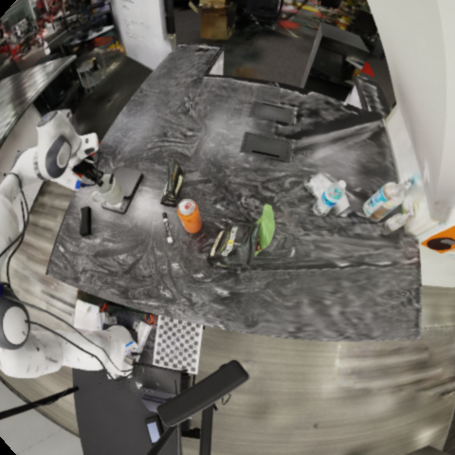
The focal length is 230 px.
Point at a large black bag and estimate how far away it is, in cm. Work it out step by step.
Pixel: (241, 238)
Edge pixels: (233, 223), (233, 267)
Span in pixels = 267 - 223 = 44 px
Real span: about 13.3 cm
Distance from the camera = focal length * real span / span in pixels = 230 * 13.3 / 44 = 69.5 cm
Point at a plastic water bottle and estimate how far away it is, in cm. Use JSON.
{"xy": [324, 201], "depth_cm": 80.6}
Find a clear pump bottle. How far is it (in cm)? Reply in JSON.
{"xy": [373, 211], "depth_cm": 87.7}
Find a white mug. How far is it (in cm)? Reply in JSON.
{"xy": [112, 198], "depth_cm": 70.1}
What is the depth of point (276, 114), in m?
1.09
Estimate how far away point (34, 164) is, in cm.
35.0
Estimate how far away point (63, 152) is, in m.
0.40
